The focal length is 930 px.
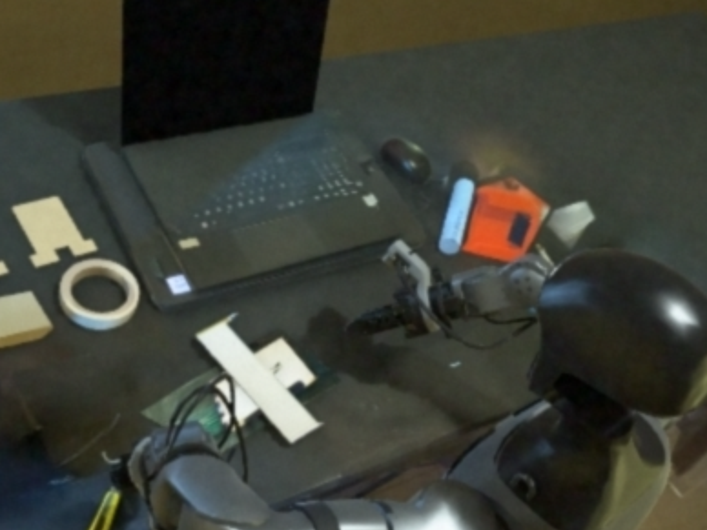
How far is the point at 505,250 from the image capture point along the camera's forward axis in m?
1.467

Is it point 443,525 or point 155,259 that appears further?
point 155,259

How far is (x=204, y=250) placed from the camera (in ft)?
4.077

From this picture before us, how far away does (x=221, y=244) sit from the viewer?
1258mm

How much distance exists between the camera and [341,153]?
57.58 inches

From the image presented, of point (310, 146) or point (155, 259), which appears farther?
point (310, 146)

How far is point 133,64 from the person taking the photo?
1246mm

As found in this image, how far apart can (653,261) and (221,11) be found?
0.793 metres

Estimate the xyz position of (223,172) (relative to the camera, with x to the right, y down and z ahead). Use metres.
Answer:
(-0.189, -0.134, 1.343)

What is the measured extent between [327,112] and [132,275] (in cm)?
48.1

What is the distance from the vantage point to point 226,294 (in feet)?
4.031

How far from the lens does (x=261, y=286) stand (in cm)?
125.9

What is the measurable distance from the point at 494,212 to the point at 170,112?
53.8 cm

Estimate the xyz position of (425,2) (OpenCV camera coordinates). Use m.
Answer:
(0.197, -0.724, 2.616)

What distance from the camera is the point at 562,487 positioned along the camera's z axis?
0.746m

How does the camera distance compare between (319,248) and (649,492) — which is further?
(319,248)

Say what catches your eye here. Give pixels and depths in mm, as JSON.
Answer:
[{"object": "cream masking tape roll", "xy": [106, 323], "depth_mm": 1141}, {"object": "laptop computer", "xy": [261, 24], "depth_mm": 1331}, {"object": "white strip", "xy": [246, 368], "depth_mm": 1160}]

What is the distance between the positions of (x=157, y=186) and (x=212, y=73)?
0.183 m
